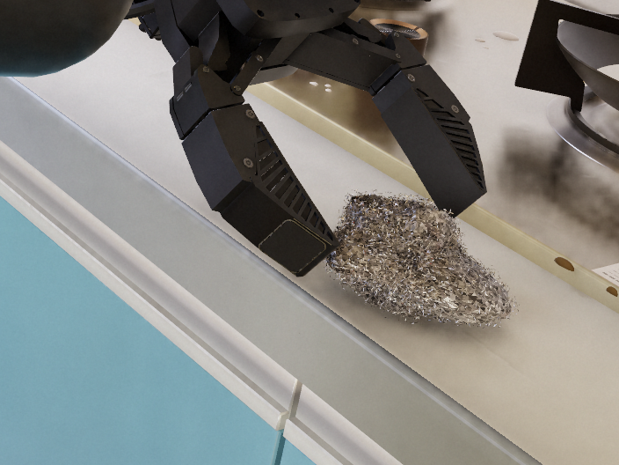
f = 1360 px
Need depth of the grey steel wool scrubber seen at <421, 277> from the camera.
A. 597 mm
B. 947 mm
A
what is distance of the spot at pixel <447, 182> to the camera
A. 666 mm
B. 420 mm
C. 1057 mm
A
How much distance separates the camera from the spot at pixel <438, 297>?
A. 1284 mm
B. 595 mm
B
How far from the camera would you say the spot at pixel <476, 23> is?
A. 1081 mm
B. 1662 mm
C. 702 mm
A
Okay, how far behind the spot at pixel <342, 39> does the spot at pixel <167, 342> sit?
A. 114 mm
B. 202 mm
A
